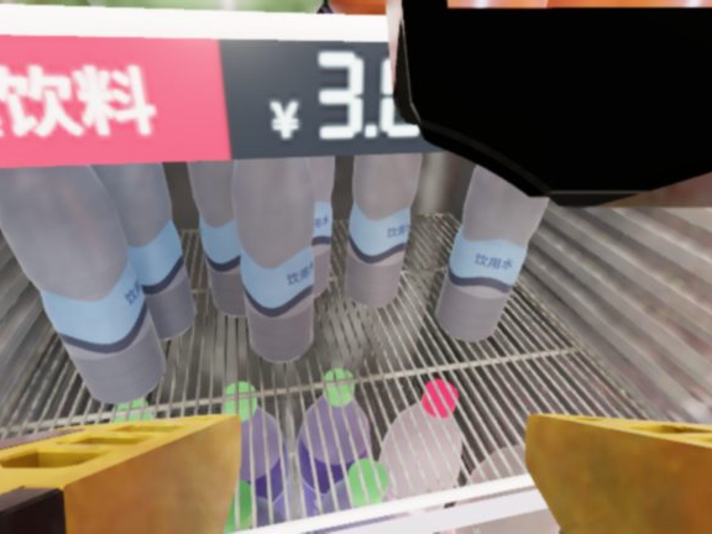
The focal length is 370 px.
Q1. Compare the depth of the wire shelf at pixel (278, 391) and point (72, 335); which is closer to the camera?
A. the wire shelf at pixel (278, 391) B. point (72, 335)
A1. B

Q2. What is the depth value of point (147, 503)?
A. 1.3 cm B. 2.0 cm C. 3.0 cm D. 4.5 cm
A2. D

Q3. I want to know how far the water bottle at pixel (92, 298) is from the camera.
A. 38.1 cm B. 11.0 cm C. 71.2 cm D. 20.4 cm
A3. D

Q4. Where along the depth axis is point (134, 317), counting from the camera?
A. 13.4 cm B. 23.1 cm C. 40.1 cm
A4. B

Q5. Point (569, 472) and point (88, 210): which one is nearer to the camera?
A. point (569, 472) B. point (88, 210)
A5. A

